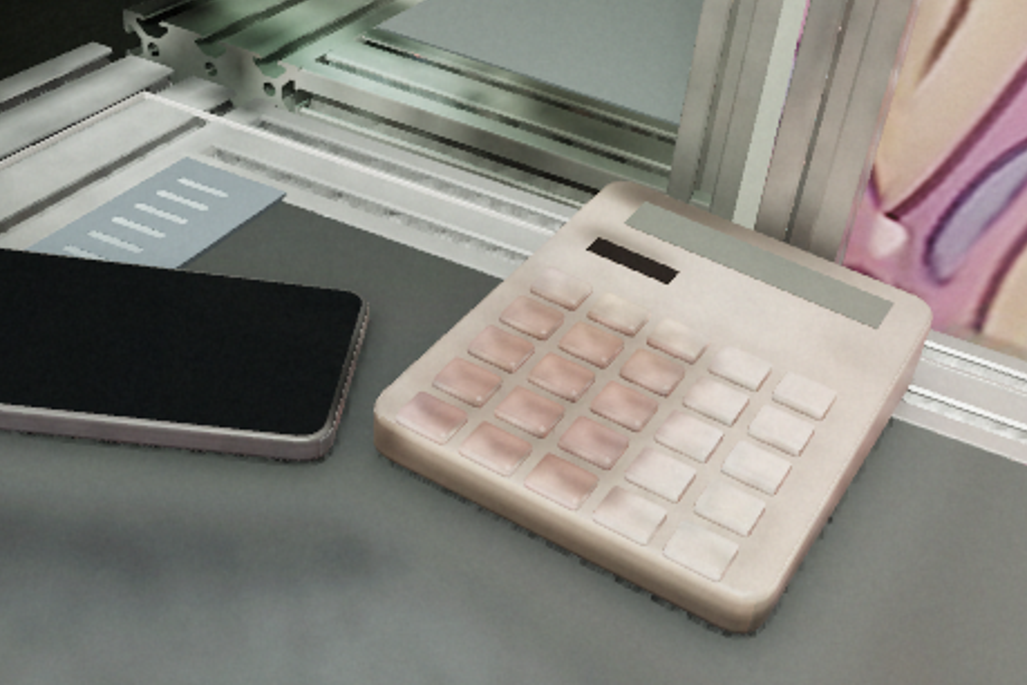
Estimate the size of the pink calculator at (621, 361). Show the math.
Physical span ≈ 12.1 cm
Edges: (490, 294), (852, 480)
Apparent span = sqrt((852 - 490)^2 + (480 - 294)^2) = 407 px
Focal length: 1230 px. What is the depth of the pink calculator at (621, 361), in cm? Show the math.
Depth = focal length * physical span / apparent span = 1230 * 12.1 / 407 = 36.6 cm
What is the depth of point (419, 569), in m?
0.31
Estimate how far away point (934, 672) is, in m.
0.31
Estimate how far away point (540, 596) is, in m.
0.31
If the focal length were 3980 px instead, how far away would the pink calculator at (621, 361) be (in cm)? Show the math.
Depth = focal length * physical span / apparent span = 3980 * 12.1 / 407 = 118.3 cm
